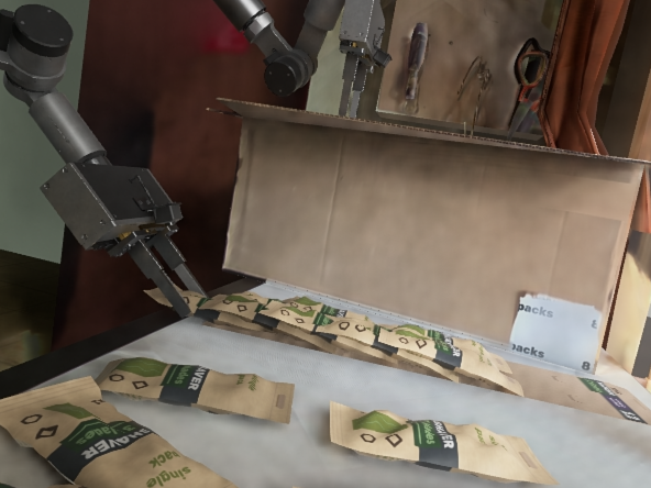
- Distance from the brown cardboard hanging strip at (619,399) to the point at (149,202) (meters)? Reply in plain English.
- About 0.562 m, straight-line.
- Taking the brown cardboard hanging strip at (619,399) as the reference, how far behind it is the point at (301,118) in depth (meters)? Reply in plain English.
- Around 0.177 m, I think.
- What is the distance between the camera and the large open brown cardboard box at (389,231) (meters)? Reply in plain English.
- It's 0.723 m away.
